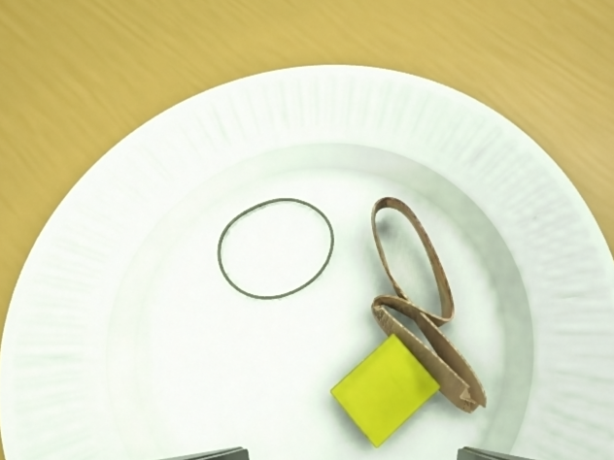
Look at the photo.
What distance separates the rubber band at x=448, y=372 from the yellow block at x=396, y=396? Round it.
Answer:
About 0.02 metres.
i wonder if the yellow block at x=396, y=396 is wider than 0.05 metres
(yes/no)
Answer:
No.
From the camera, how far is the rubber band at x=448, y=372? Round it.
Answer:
About 0.16 metres.
